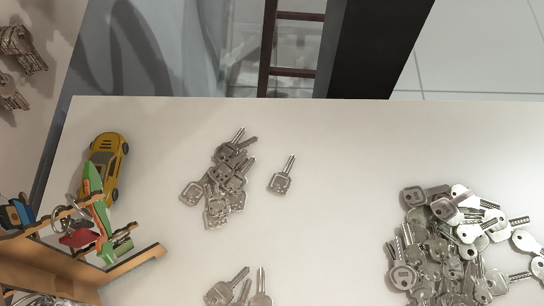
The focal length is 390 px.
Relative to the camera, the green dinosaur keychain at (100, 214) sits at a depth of 10.3 inches.
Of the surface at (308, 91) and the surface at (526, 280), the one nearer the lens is the surface at (526, 280).
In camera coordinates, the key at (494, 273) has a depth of 13.9 inches.
